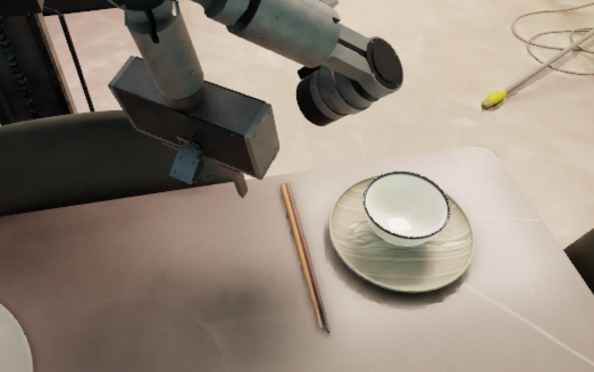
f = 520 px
From the camera's viewpoint, the closer of the point at (434, 354) and the dark chopstick at pixel (295, 215) is the point at (434, 354).
In this image, the depth of the point at (106, 353) is roughly 61.0cm.
The difference in camera distance, the point at (319, 141) minus the point at (15, 254), is 126.2cm.
